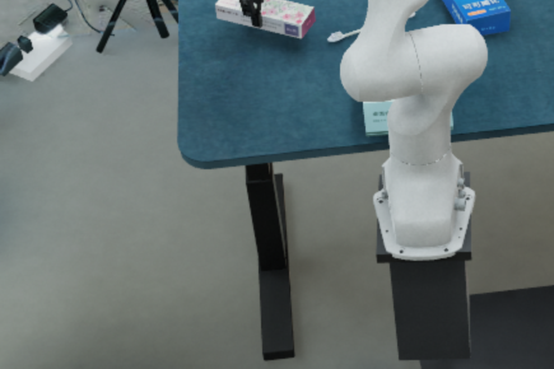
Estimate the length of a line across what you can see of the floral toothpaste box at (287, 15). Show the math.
True size ≈ 7.2 cm
Edge pixels: (283, 34), (291, 1)
Apparent size = √((291 - 283)² + (34 - 1)²) = 34 px
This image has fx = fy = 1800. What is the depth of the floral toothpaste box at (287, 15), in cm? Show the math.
Depth = focal length × true size / apparent size = 1800 × 7.2 / 34 = 381.2 cm
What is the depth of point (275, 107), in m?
3.554
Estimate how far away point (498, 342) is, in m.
3.789
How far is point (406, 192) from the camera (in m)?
3.199
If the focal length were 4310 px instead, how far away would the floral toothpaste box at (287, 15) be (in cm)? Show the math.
Depth = focal length × true size / apparent size = 4310 × 7.2 / 34 = 912.7 cm
